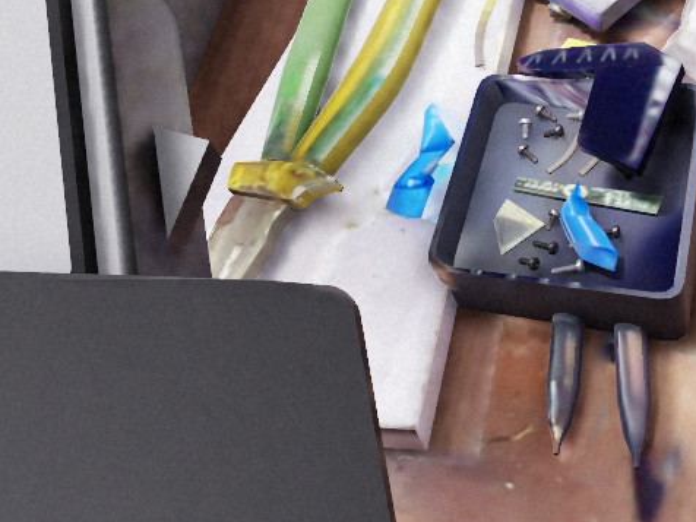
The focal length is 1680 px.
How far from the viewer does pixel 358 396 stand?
306mm

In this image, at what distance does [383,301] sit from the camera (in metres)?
0.634

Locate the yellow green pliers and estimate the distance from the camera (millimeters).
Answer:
[247, 228], 655 millimeters

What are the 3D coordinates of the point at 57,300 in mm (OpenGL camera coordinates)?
(-49, -7, -288)

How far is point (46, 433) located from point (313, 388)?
0.167 ft

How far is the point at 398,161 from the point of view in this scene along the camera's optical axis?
2.196 ft

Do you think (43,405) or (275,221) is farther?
(275,221)

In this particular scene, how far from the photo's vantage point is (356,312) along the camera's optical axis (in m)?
0.315

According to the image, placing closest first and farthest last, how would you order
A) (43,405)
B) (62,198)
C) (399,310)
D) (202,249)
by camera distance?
(43,405) < (62,198) < (202,249) < (399,310)

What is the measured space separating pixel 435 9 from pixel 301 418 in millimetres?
414

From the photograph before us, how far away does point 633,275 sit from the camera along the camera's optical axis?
0.614 m

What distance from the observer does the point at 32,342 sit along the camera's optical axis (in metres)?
0.282

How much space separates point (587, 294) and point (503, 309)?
0.043 metres

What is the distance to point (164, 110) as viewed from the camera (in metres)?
0.375

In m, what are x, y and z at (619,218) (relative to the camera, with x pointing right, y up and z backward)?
(0.101, 0.016, -0.628)

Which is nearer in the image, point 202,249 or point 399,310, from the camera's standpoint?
point 202,249

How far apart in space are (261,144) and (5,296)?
0.413m

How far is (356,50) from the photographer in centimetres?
70.7
